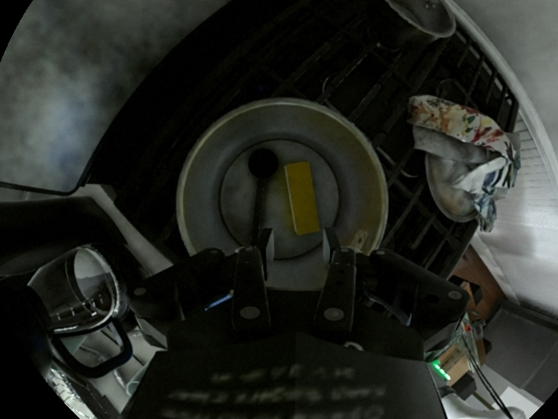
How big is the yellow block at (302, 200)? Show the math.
True size: about 8.2 cm
Edges: (296, 162), (308, 233)
Apparent size = sqrt((308 - 296)^2 + (233 - 162)^2) = 72 px
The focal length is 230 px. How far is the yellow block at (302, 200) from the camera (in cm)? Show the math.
Distance = focal length * true size / apparent size = 230 * 8.2 / 72 = 26.2 cm
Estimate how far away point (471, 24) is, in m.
0.39
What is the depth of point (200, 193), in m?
0.22
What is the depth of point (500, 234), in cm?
102.8
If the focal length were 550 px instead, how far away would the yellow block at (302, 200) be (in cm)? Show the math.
Distance = focal length * true size / apparent size = 550 * 8.2 / 72 = 62.6 cm
